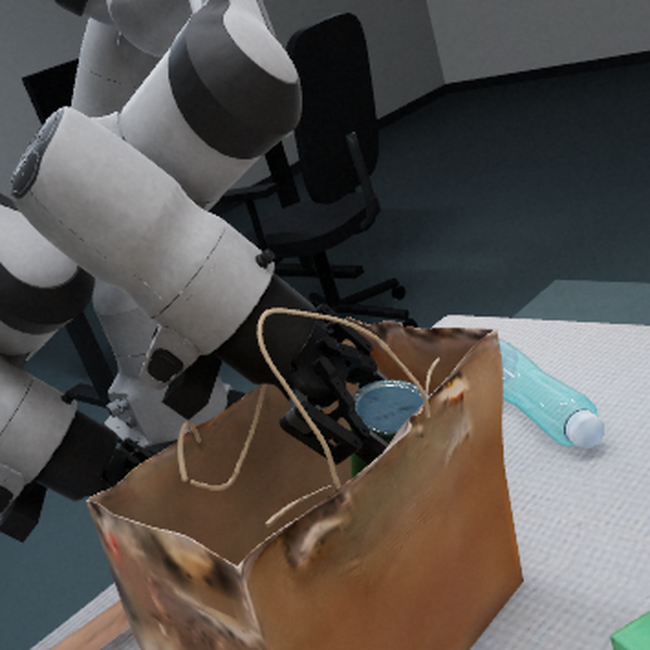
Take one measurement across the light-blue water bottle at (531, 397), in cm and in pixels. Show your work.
True size: about 5.2 cm
Endpoints: (522, 410), (550, 375)
Size in the image = sqrt((550 - 522)^2 + (410 - 375)^2) = 45 px
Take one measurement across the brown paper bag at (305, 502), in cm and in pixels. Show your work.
True size: about 29.7 cm
Endpoints: (204, 423), (479, 638)
Size in the image = sqrt((479 - 204)^2 + (638 - 423)^2) = 349 px
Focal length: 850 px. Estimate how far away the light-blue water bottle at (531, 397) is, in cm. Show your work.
Distance = focal length * true size / size in the image = 850 * 5.2 / 45 = 98.2 cm
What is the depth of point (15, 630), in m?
2.21
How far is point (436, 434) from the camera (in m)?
0.63
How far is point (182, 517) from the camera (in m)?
0.67
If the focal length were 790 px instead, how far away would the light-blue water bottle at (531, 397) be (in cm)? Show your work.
Distance = focal length * true size / size in the image = 790 * 5.2 / 45 = 91.3 cm
